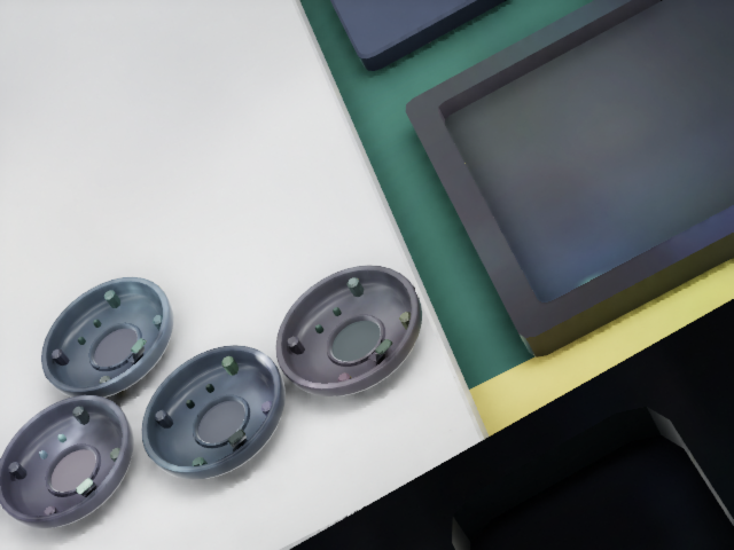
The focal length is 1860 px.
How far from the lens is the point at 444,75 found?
61.1 centimetres

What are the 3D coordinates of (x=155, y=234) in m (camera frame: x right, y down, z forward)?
(-0.067, -0.013, 0.590)

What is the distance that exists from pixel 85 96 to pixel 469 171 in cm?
15.8

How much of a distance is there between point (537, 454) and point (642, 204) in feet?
0.481

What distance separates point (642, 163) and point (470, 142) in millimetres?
61

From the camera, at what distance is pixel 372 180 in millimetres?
566

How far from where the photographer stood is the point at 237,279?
56.1 centimetres

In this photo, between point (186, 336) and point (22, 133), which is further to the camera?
point (22, 133)

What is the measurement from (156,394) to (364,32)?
164 mm

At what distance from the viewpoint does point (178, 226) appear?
0.588m

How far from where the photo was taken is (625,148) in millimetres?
550

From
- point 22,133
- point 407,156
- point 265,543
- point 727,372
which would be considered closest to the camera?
point 727,372

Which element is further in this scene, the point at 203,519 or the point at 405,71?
the point at 405,71

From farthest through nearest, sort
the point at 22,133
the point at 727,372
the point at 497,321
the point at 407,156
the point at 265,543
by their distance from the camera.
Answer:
the point at 22,133, the point at 407,156, the point at 497,321, the point at 265,543, the point at 727,372

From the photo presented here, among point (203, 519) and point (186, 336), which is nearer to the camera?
point (203, 519)

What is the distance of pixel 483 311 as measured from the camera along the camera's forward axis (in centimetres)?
53.7

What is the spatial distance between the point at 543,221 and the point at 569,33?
0.073 meters

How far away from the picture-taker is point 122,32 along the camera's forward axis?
67.0 cm

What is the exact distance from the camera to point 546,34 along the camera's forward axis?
588 millimetres

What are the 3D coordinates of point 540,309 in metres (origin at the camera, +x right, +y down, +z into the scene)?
(0.048, 0.010, 0.515)

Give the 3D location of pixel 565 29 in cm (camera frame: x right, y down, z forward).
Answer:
(6.3, -7.8, 58.6)

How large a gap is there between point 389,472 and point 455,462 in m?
0.077

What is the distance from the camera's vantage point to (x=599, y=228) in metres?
0.534
